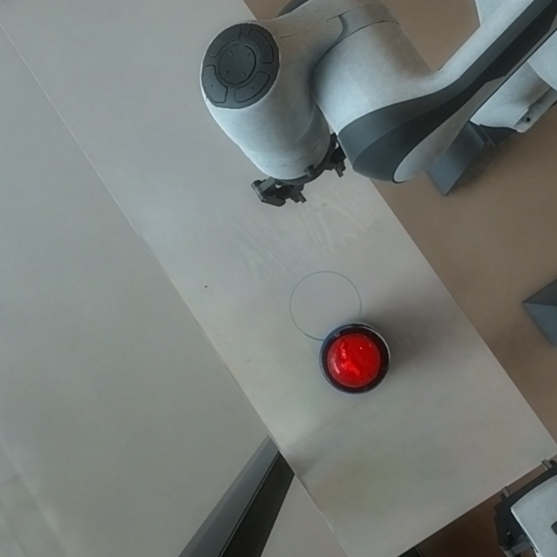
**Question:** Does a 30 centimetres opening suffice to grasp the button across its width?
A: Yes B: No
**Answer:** A

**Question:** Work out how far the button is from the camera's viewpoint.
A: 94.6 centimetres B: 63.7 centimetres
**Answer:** A

